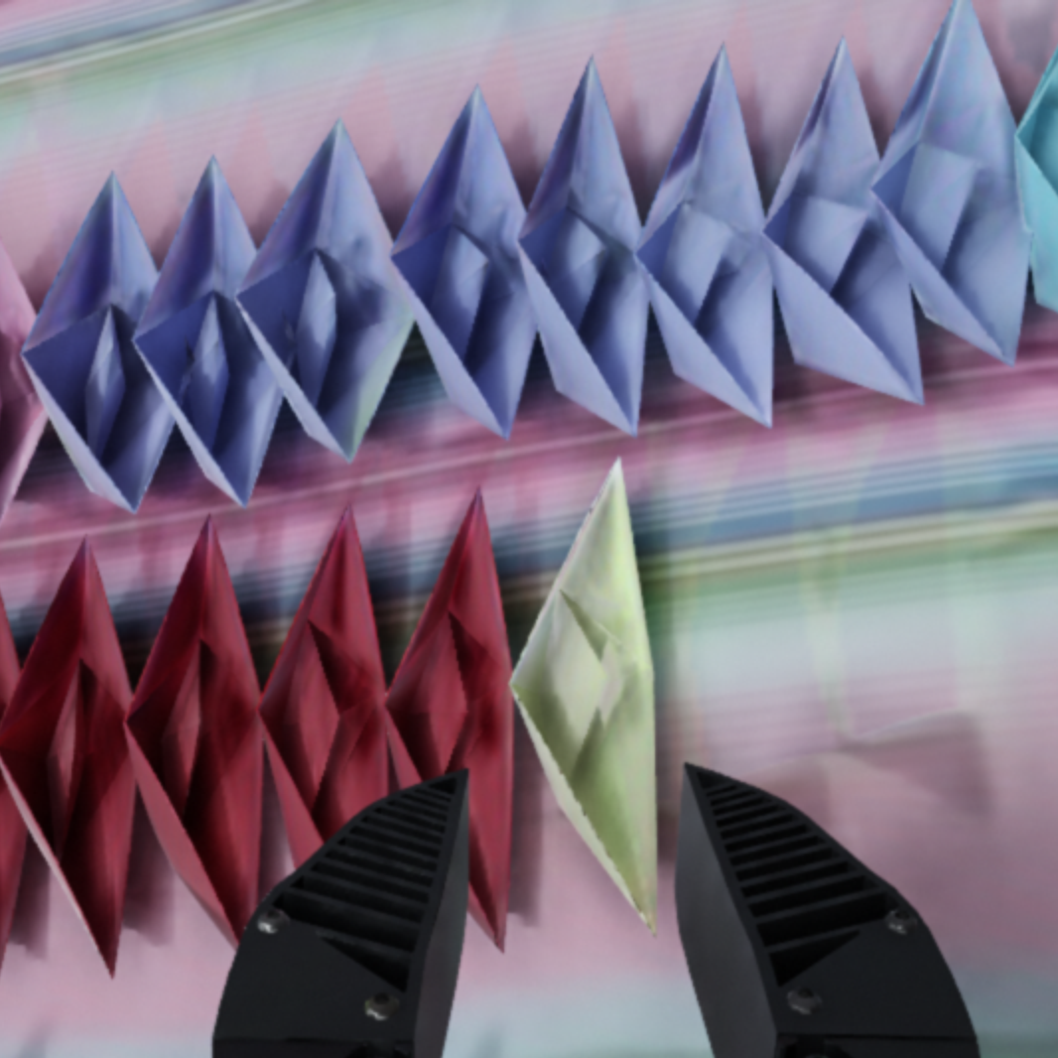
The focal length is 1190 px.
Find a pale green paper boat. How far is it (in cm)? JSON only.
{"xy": [576, 699], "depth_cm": 23.7}
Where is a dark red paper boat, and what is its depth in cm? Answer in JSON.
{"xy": [213, 796], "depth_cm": 25.9}
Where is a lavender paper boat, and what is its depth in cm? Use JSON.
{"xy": [824, 284], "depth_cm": 24.6}
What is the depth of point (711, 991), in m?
0.166
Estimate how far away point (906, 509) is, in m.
0.243
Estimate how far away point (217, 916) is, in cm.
24.5
